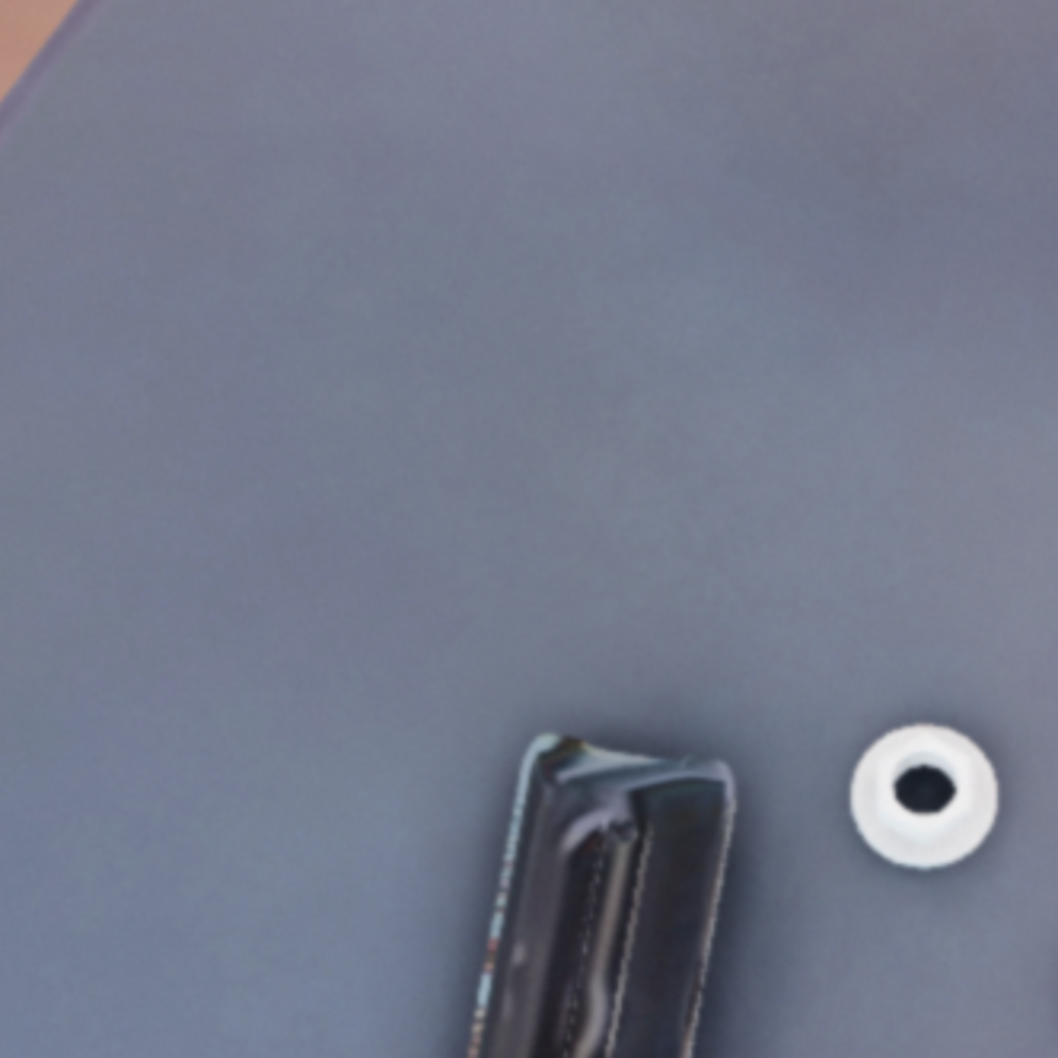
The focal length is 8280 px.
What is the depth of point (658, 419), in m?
1.878
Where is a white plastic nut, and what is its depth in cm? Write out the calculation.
Pixel: (967, 807)
Edges: (850, 796), (996, 796)
Size in the image = 996 − 850 = 146 px
Physical size ≈ 3.3 cm
Depth = focal length × physical size ÷ size in the image = 8280 × 3.3 ÷ 146 = 187.2 cm
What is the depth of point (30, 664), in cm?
185.6
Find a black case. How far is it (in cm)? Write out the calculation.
Pixel: (626, 948)
Edges: (485, 970), (697, 1008)
Size in the image = √((697 − 485)² + (1008 − 970)²) = 215 px
Physical size ≈ 4.7 cm
Depth = focal length × physical size ÷ size in the image = 8280 × 4.7 ÷ 215 = 181.0 cm
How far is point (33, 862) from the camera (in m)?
1.842
